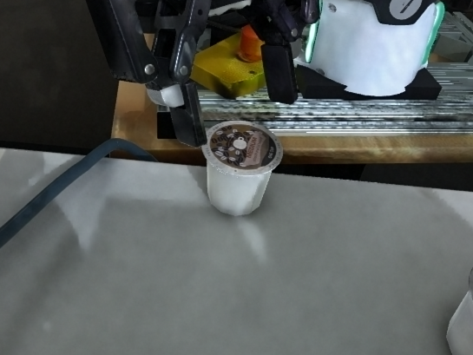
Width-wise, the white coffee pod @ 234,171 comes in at 42 mm.
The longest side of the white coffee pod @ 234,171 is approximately 61 mm.
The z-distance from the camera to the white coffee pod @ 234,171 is 249 mm.
